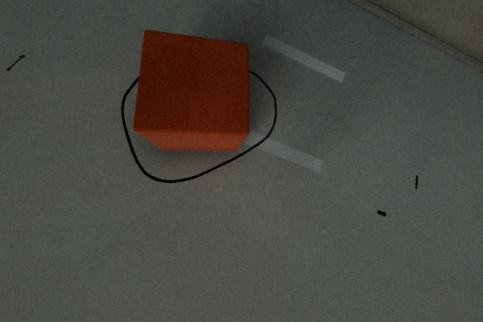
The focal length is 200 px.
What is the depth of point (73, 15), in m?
0.139
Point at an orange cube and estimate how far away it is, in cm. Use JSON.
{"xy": [181, 104], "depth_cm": 9.1}
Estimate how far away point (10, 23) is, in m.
0.129
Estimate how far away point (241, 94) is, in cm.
9.9
